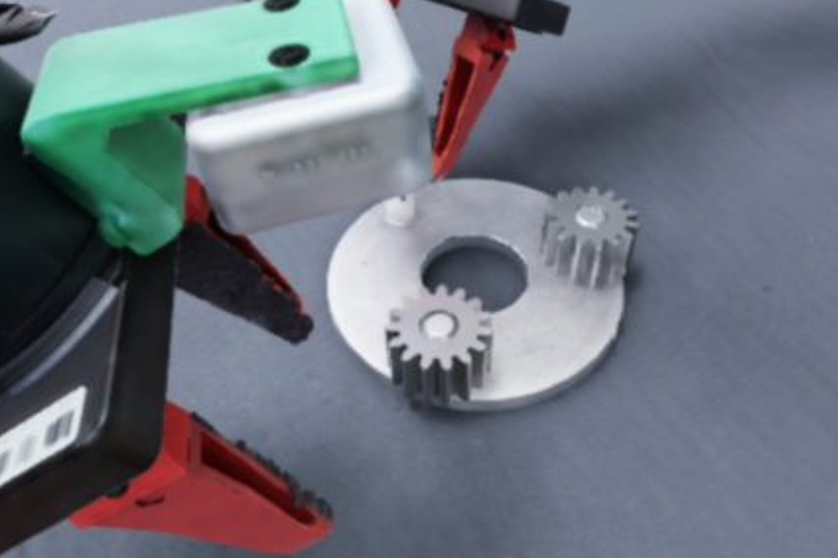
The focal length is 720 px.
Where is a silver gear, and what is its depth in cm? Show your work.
Position in the image: (558, 231)
Edge pixels: (575, 283), (598, 193)
Span in the image = √((598 − 575)² + (283 − 193)²) = 93 px
Physical span ≈ 4.4 cm
Depth = focal length × physical span ÷ span in the image = 720 × 4.4 ÷ 93 = 34.1 cm
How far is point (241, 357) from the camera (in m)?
0.31
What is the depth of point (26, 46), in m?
0.52
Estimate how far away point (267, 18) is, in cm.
13.2
